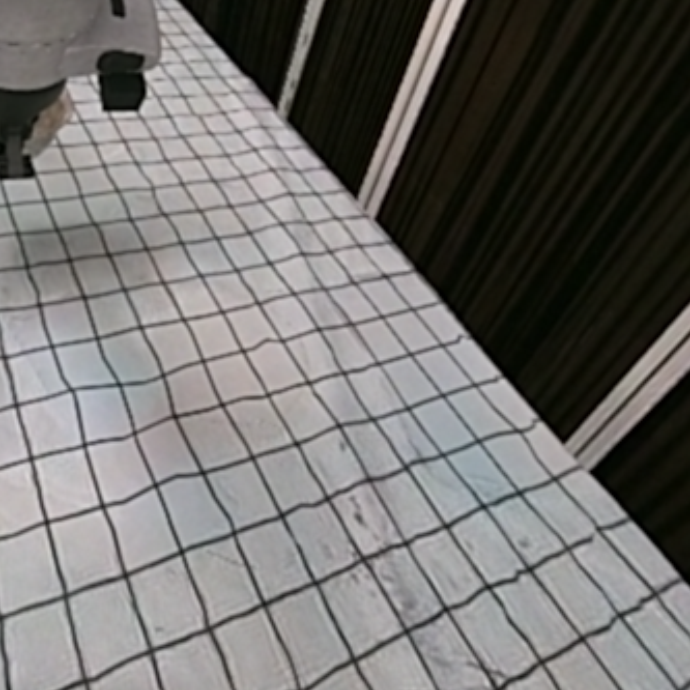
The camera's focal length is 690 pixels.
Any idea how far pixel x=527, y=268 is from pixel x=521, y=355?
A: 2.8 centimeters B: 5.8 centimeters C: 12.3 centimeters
C
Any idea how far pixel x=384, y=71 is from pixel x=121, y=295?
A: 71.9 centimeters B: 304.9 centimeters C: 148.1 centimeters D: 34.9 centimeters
A
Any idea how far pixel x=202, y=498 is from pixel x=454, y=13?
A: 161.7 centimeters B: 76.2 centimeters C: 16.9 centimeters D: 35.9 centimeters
B
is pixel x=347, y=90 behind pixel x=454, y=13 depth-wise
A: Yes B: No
A
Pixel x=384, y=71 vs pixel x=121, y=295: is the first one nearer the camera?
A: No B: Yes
A
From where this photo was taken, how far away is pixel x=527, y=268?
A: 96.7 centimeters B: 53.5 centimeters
A
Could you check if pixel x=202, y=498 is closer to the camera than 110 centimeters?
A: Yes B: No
A
